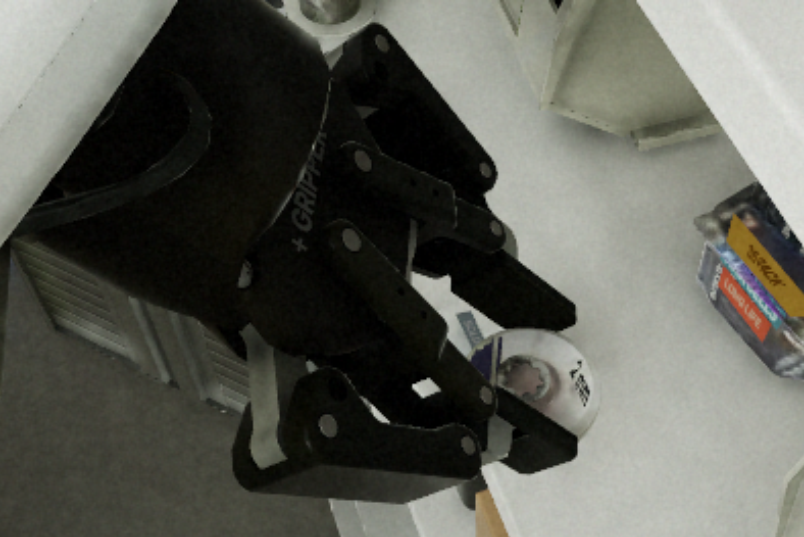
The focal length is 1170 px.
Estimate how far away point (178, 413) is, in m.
1.64
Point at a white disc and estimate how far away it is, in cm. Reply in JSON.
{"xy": [505, 364], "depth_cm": 35.6}
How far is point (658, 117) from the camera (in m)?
0.60
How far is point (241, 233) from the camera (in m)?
0.25
